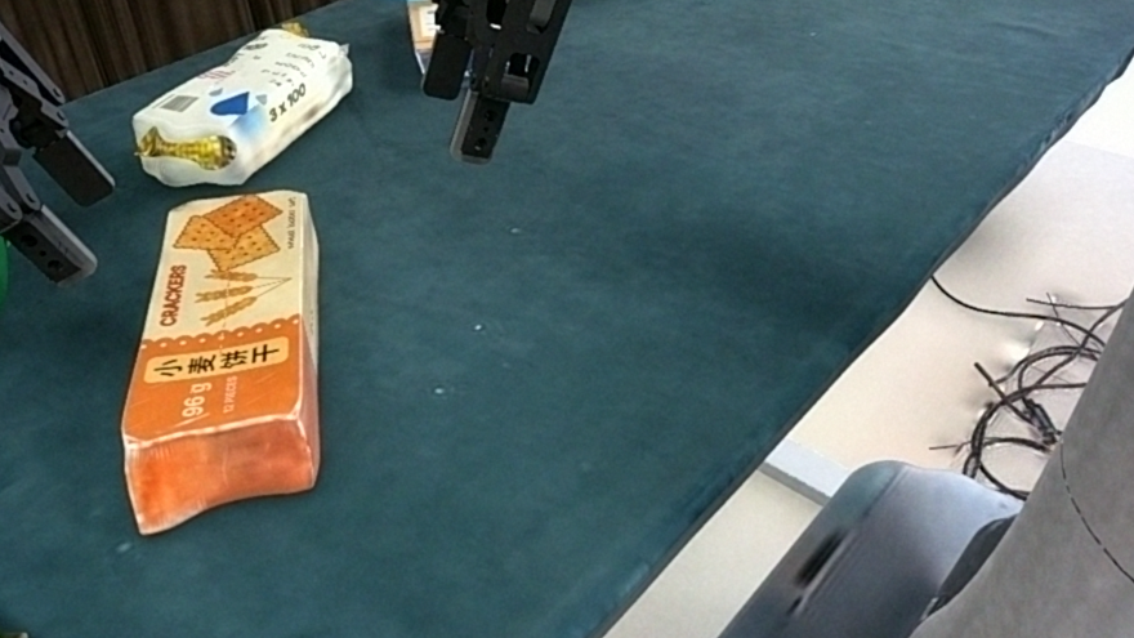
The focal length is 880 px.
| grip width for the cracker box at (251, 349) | 0.092 m |
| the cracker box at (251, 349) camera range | 0.458 m |
